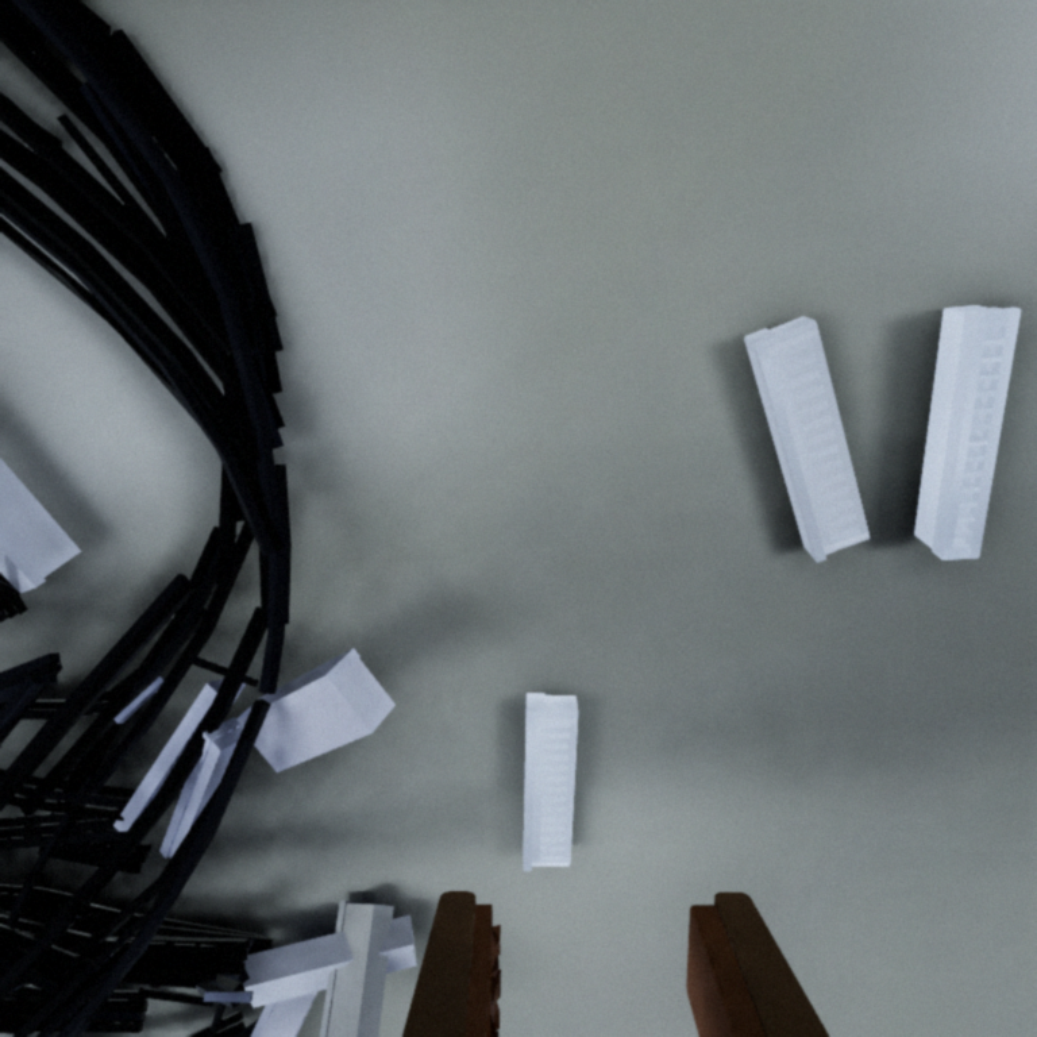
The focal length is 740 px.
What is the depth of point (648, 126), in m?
0.082
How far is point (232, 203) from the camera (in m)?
0.085
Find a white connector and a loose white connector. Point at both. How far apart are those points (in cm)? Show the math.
White connector: at (542, 727), depth ≈ 10.8 cm
Loose white connector: at (801, 358), depth ≈ 8.8 cm
Difference in the image plane ≈ 5.8 cm
Depth difference = 10.8 - 8.8 = 2.0 cm
Total distance = √(difference in the image plane² + depth difference²) = √(5.8² + 2.0²) = 6.1 cm
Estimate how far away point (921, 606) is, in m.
0.106
